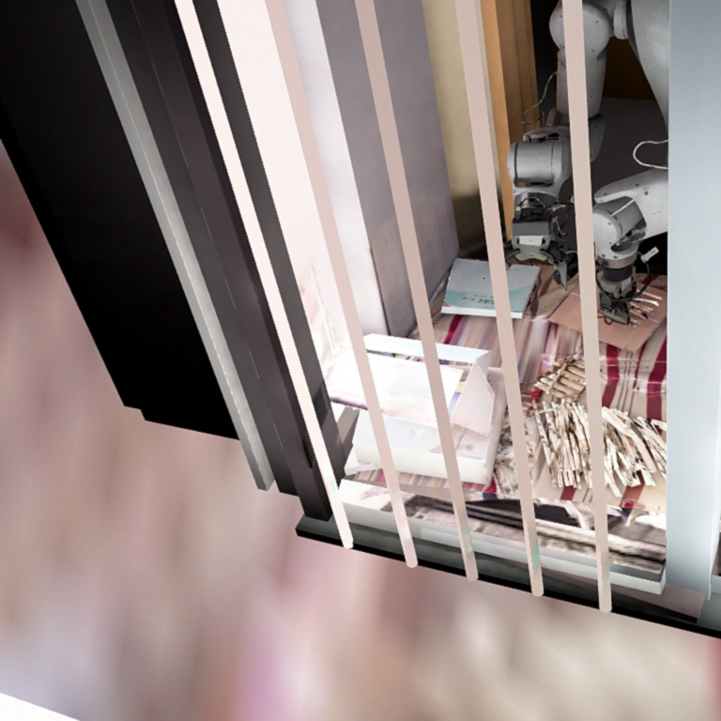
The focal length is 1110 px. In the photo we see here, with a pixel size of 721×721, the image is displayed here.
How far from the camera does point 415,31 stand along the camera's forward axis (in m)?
2.012

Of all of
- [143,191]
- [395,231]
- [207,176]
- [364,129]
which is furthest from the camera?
[143,191]

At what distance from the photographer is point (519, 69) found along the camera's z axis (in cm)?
227.2

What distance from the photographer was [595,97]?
2.202 meters

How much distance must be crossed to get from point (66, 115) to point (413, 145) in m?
0.896

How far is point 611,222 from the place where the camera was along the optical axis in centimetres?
194.9

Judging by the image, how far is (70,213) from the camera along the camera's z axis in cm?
277.6

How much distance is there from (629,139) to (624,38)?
1.945 meters

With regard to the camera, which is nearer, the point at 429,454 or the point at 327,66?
the point at 327,66

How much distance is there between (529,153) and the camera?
2002 millimetres

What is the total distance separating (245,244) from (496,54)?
0.796 meters

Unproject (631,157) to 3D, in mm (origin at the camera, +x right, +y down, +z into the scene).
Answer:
(939, -705, 3850)

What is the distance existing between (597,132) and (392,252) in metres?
0.501

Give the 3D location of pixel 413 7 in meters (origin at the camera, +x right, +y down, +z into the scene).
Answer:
(0.095, -0.631, 1.987)

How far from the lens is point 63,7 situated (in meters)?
2.313

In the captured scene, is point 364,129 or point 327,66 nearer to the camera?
point 327,66

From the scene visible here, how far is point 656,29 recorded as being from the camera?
1937 millimetres

